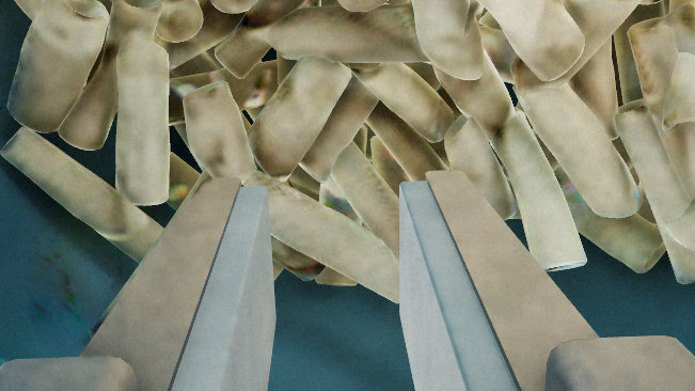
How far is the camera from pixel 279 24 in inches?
6.44

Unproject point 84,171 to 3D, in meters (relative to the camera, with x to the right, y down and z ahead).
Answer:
(-0.057, -0.005, 0.163)

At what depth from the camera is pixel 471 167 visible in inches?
6.64

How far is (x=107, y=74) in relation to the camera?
163 mm

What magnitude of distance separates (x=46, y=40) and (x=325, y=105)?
58 mm

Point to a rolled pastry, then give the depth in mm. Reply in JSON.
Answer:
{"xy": [590, 141], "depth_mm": 154}

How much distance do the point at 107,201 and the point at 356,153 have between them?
0.184 ft

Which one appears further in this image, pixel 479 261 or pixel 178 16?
pixel 178 16

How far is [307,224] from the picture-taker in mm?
159

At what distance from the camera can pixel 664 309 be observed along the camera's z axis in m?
0.169

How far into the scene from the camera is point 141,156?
0.538 feet

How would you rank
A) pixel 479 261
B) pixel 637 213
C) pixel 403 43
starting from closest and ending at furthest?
pixel 479 261 < pixel 403 43 < pixel 637 213

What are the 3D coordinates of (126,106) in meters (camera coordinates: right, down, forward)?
(-0.048, -0.019, 0.162)

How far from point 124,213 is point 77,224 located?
1.9cm

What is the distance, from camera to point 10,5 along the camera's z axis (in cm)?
18.0

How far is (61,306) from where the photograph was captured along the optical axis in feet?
0.496

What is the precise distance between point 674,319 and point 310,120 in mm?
91

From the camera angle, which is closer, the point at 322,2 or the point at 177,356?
the point at 177,356
